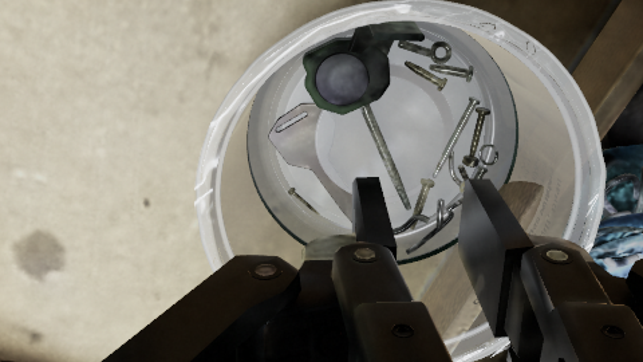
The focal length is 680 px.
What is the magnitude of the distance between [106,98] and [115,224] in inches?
2.00

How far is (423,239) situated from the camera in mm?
260

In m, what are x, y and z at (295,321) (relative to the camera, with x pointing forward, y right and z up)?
(0.121, -0.005, -0.025)

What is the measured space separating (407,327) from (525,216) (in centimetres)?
13.9

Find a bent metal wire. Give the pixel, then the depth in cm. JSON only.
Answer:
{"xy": [446, 221], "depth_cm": 26.0}

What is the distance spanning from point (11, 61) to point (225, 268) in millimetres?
163

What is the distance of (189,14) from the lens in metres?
0.238

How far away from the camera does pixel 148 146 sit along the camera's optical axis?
0.840 feet

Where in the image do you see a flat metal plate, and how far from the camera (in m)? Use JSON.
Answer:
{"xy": [295, 140], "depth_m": 0.252}

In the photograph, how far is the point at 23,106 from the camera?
0.249 meters

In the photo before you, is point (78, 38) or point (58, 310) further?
point (58, 310)

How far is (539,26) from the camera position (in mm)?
241

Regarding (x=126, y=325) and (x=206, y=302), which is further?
(x=126, y=325)

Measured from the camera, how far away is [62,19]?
0.237 m

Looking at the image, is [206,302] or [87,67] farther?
[87,67]

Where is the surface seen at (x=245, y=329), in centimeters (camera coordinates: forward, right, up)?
(11.1, -1.2, -2.4)

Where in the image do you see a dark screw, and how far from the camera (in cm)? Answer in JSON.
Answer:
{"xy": [469, 160], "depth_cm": 25.2}

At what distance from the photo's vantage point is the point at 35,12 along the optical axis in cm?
23.6

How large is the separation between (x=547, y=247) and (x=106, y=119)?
17.6 centimetres

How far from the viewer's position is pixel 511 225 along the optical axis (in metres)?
0.144
